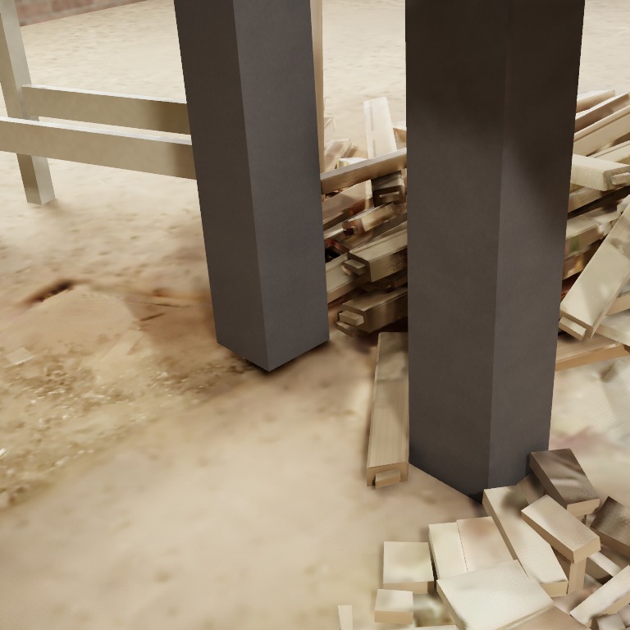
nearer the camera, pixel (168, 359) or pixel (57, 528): Pixel (57, 528).
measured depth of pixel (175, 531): 1.23 meters.
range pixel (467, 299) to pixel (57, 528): 0.63 meters.
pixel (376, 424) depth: 1.37 meters.
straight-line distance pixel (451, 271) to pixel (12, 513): 0.69 meters.
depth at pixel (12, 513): 1.29 meters.
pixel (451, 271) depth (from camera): 1.13 meters.
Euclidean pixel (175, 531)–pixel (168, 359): 0.45 meters.
